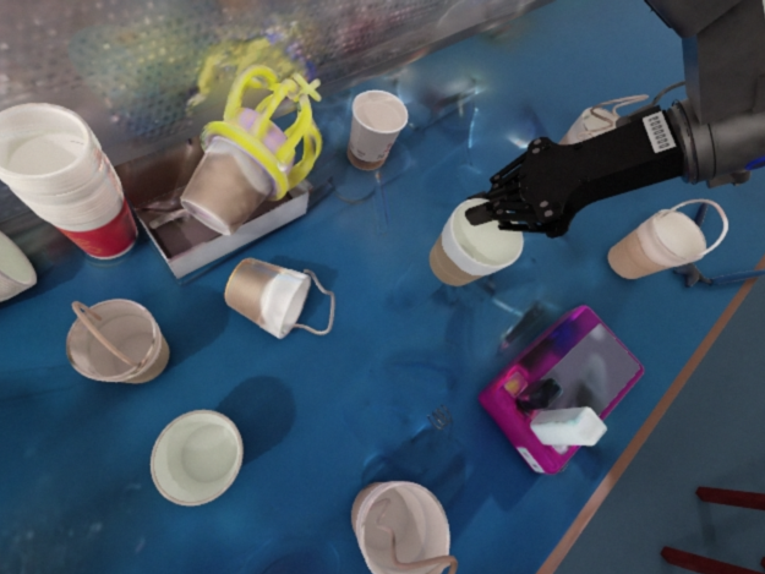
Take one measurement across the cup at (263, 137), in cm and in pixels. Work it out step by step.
True size ≈ 18.9 cm
Edges: (206, 226), (302, 78)
Size in pixels = sqrt((302 - 206)^2 + (226 - 78)^2) = 176 px
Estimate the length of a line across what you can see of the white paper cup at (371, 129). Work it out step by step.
True size ≈ 5.8 cm
Edges: (351, 128), (398, 132)
Size in pixels = sqrt((398 - 351)^2 + (132 - 128)^2) = 47 px
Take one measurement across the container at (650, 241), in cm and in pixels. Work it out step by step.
True size ≈ 7.1 cm
Edges: (657, 211), (677, 266)
Size in pixels = sqrt((677 - 657)^2 + (266 - 211)^2) = 59 px
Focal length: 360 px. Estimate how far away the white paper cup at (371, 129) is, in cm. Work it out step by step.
Distance = focal length * true size / size in pixels = 360 * 5.8 / 47 = 44.4 cm
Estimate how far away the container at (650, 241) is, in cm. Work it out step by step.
Distance = focal length * true size / size in pixels = 360 * 7.1 / 59 = 43.3 cm
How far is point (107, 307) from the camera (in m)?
0.300
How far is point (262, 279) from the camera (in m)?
0.338
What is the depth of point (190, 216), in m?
0.406
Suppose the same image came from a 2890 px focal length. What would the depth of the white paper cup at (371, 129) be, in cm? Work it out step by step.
Distance = focal length * true size / size in pixels = 2890 * 5.8 / 47 = 356.6 cm
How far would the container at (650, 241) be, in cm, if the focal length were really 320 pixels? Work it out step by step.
Distance = focal length * true size / size in pixels = 320 * 7.1 / 59 = 38.5 cm
